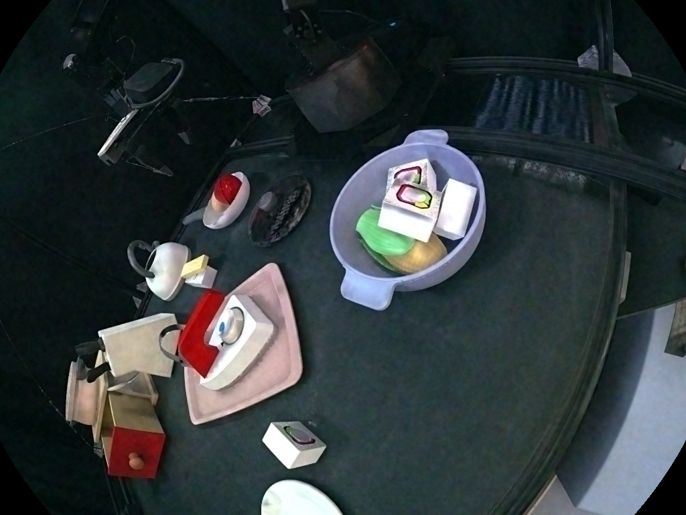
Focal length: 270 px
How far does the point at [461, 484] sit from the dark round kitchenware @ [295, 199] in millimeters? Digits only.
339

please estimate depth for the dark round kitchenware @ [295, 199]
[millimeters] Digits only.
332

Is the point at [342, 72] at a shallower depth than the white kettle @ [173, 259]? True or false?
true

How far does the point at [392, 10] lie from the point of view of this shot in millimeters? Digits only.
312

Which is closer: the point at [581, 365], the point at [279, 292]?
point at [581, 365]

